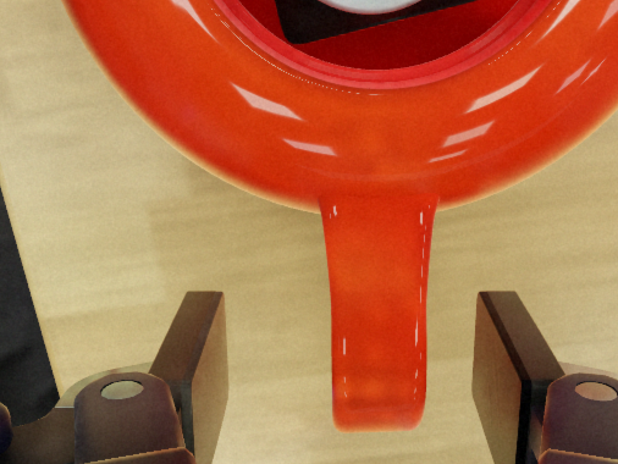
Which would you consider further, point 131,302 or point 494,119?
point 131,302

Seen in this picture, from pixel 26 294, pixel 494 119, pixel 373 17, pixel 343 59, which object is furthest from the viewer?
pixel 26 294

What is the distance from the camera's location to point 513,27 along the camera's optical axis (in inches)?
4.31

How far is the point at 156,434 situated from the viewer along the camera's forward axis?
88mm

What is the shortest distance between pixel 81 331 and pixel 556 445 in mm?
152

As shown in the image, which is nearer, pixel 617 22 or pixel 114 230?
pixel 617 22

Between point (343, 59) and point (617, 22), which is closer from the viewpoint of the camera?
point (617, 22)

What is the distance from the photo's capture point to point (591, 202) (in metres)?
0.19

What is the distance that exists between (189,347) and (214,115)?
35 millimetres

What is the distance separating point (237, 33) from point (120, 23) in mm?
16

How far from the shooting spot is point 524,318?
126mm

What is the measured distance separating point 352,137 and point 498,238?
10.1 cm

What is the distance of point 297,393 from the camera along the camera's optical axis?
212 mm

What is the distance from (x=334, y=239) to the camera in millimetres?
115

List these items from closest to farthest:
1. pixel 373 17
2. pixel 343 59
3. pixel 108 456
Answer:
pixel 108 456 → pixel 373 17 → pixel 343 59

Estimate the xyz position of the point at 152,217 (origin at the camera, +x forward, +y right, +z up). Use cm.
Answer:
(19.9, -4.0, 0.3)

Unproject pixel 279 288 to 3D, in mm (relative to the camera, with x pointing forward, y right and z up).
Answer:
(203, -8, -15)

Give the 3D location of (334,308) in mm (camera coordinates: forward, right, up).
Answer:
(115, 4, -11)

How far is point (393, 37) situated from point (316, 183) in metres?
0.08

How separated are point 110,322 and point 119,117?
55mm

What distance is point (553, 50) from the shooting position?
102 millimetres

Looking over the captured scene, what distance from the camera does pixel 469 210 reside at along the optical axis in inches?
7.70

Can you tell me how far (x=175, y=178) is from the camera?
0.641 feet
